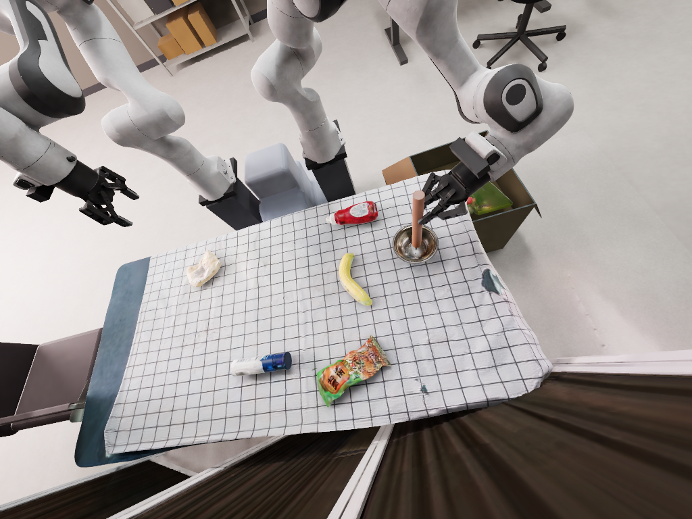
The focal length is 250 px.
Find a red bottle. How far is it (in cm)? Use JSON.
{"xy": [351, 215], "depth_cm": 84.0}
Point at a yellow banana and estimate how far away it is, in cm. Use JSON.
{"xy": [353, 287], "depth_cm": 76.1}
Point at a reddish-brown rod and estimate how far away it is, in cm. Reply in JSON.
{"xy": [418, 212], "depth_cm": 58.0}
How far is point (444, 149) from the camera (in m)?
1.302
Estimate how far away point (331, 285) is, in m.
0.811
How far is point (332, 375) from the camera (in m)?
0.665
